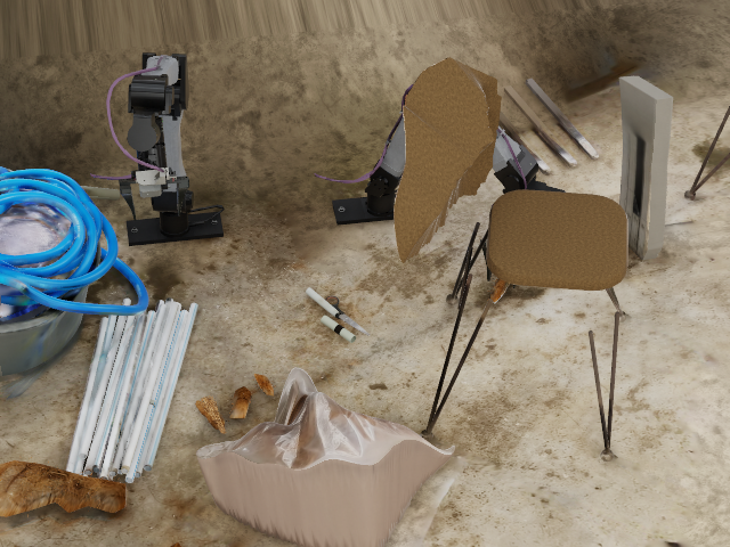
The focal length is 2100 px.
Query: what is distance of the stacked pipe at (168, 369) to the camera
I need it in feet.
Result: 14.1ft.
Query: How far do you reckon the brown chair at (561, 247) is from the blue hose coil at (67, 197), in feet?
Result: 3.4ft.
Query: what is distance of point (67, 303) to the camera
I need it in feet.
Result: 13.7ft.
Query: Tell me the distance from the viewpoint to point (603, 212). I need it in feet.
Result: 13.4ft.
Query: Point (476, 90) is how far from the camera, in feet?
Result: 13.2ft.
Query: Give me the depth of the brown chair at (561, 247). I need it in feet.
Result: 13.1ft.
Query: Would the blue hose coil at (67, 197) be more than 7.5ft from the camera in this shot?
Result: Yes.
